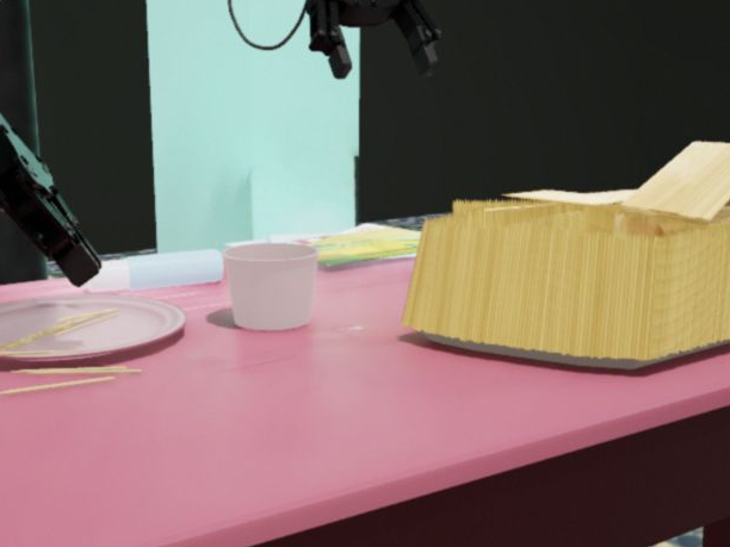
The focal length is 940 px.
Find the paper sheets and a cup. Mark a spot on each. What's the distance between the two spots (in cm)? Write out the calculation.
Paper sheets: at (352, 244), depth ~ 86.9 cm
Cup: at (277, 280), depth ~ 59.2 cm
Gap across the image ~ 8.8 cm
Depth gap = 86.9 - 59.2 = 27.7 cm
Distance = sqrt(gap across the image**2 + depth gap**2) = sqrt(8.8**2 + 27.7**2) = 29.1 cm
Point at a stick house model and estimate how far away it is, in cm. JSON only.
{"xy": [544, 285], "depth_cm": 50.9}
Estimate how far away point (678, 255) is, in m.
0.490
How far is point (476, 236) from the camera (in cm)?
52.6
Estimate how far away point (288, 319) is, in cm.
60.2
